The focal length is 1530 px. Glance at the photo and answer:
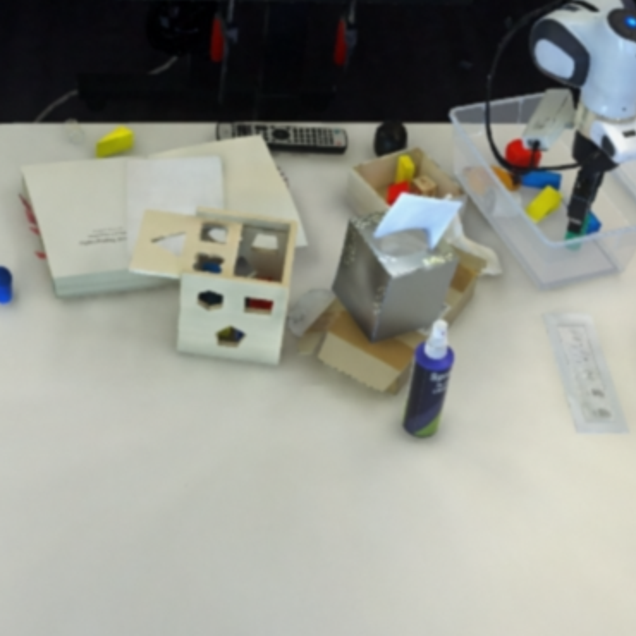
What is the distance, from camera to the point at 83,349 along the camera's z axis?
2.061 meters

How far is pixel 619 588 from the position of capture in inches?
73.32

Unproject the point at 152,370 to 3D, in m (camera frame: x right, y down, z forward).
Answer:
(-0.220, 0.070, 2.047)

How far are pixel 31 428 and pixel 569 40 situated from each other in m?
0.888

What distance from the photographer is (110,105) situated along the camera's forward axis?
370.1 cm

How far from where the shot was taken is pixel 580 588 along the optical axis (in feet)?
6.090

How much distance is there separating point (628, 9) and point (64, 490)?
3.239 feet

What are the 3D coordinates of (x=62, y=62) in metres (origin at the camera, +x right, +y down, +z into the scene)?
(-0.626, -0.628, 3.805)

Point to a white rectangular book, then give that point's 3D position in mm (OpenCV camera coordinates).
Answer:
(83, 220), at (-331, -137, 2182)

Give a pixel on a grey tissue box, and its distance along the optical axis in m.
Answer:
(411,293), 2.015 m

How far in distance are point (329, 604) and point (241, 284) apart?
437 mm

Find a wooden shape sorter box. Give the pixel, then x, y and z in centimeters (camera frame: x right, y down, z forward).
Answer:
[207, 250], at (-14.6, -9.0, 203.5)

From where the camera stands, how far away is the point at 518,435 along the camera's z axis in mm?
2031

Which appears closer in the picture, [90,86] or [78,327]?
[78,327]

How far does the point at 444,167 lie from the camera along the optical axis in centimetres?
243.7

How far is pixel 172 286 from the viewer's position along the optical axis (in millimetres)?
2169

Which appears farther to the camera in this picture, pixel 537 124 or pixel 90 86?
pixel 90 86

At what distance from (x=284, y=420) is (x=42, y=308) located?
1.237 feet

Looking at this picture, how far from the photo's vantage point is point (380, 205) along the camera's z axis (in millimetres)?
2266

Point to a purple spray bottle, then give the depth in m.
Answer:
[427, 420], 1.980 m

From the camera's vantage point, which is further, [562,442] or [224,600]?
[562,442]
